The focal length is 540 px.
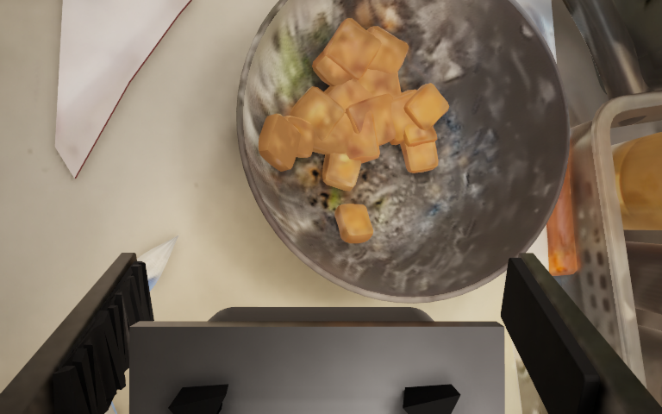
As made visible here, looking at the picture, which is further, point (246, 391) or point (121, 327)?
point (121, 327)

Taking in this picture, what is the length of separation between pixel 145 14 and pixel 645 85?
0.326m

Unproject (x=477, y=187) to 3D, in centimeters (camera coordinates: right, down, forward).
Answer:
(8.6, -1.1, 32.0)

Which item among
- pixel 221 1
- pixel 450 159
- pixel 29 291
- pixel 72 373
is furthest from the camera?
pixel 450 159

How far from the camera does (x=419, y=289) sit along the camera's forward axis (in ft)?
0.888

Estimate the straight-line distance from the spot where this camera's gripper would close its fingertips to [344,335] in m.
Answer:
0.110

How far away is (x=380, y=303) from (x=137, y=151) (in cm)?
16.5

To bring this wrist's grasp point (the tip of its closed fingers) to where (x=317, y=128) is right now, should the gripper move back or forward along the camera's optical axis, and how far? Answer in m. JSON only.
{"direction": "forward", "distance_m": 0.155}

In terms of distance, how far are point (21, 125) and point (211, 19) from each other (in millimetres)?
116

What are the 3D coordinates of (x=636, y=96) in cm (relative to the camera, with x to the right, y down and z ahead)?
(18.7, -6.8, 33.2)

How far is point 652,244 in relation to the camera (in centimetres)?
36.3

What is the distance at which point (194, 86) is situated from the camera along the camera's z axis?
305 mm

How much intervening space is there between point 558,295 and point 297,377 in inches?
4.05

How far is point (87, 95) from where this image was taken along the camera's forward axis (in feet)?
0.943

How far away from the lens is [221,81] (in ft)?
1.013

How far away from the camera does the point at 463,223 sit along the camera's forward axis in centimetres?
31.2

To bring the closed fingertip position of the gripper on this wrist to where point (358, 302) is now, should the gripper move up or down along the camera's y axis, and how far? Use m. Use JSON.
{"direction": "down", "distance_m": 0.035}

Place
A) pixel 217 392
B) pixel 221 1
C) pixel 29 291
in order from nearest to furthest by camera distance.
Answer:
pixel 217 392 → pixel 29 291 → pixel 221 1

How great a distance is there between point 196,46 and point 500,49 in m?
0.170

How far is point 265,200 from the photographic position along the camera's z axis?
0.824 ft

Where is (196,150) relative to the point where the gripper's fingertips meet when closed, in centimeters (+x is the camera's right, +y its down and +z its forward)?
(-7.4, -5.3, 15.6)

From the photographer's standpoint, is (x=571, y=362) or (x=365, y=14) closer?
(x=571, y=362)

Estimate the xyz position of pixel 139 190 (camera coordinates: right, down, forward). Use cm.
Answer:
(-10.5, -0.9, 29.6)

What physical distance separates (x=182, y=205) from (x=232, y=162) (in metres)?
0.037

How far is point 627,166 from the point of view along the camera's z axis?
0.315 meters

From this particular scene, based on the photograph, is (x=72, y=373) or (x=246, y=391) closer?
(x=246, y=391)

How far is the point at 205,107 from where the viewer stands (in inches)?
12.04
